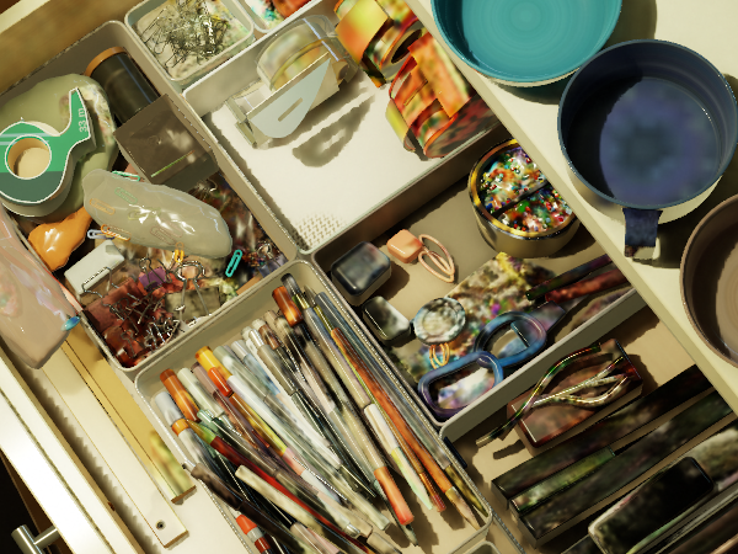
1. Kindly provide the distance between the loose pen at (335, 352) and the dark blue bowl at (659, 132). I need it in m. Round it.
0.3 m
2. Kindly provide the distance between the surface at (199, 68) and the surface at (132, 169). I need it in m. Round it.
0.1 m
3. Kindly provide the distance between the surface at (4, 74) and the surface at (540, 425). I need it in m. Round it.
0.4 m
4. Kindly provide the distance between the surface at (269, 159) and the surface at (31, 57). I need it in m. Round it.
0.2 m
